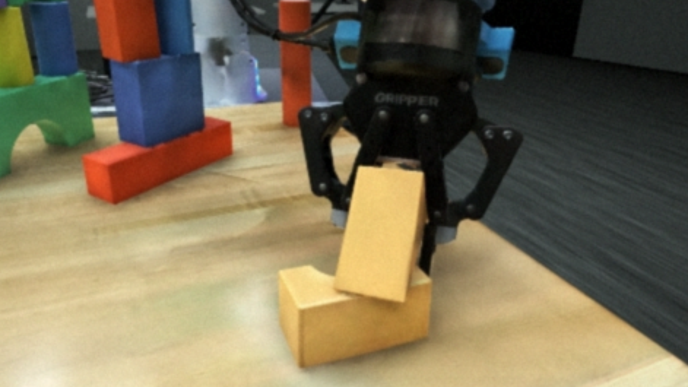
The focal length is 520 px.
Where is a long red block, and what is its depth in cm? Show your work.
Position in the image: (177, 159)
Opposite edges: (86, 184), (231, 135)
Size in pixels = √((231 - 86)² + (184 - 135)²) = 153 px
Actual size ≈ 15.2 cm
Distance from the camera = focal length · actual size / size in pixels = 520 · 15.2 / 153 = 51.7 cm
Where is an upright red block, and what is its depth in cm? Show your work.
Position in the image: (116, 28)
Opposite edges: (96, 16), (154, 8)
Size in pixels = √((154 - 96)² + (16 - 8)²) = 59 px
Actual size ≈ 5.0 cm
Distance from the camera = focal length · actual size / size in pixels = 520 · 5.0 / 59 = 44.1 cm
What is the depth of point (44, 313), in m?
0.308
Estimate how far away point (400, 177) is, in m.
0.290
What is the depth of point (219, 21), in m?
0.989
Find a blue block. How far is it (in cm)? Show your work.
Position in the image: (145, 100)
Opposite edges: (115, 105), (202, 95)
Size in pixels = √((202 - 115)² + (105 - 95)²) = 88 px
Actual size ≈ 8.1 cm
Distance from the camera = focal length · actual size / size in pixels = 520 · 8.1 / 88 = 47.9 cm
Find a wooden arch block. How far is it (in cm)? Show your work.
Position in the image: (341, 327)
Opposite edges: (279, 317), (429, 315)
Size in pixels = √((429 - 279)² + (317 - 315)²) = 150 px
Actual size ≈ 8.3 cm
Distance from the camera = focal length · actual size / size in pixels = 520 · 8.3 / 150 = 28.8 cm
